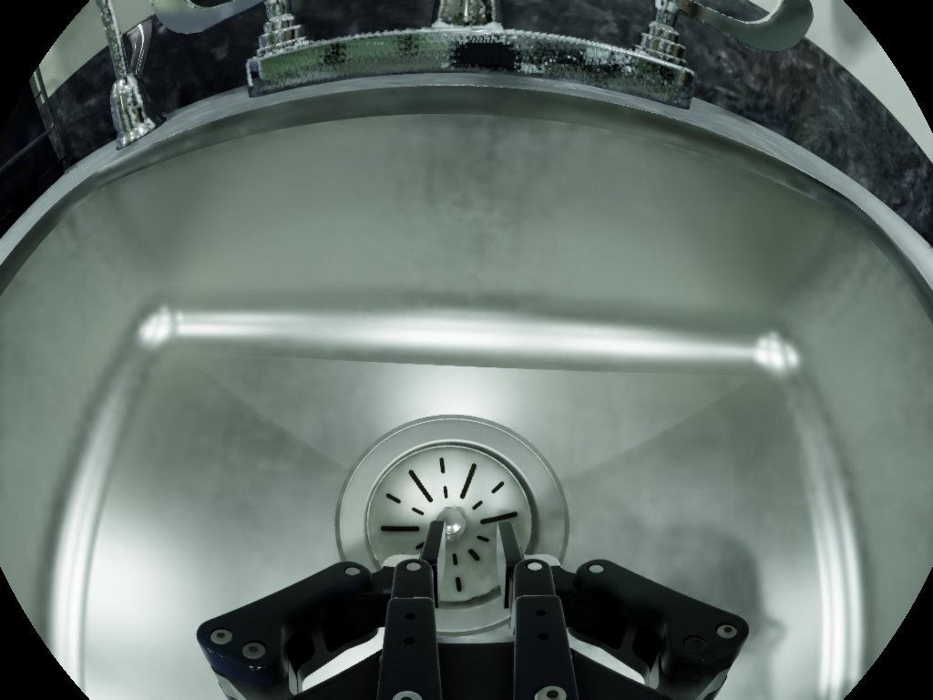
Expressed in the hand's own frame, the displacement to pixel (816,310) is 9.9 in right, 4.5 in up and 0.8 in forward.
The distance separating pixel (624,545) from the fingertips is 3.2 in.
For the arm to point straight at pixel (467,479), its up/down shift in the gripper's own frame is 0.5 in up.
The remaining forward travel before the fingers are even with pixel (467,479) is 1.9 in.
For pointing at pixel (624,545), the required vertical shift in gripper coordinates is down.
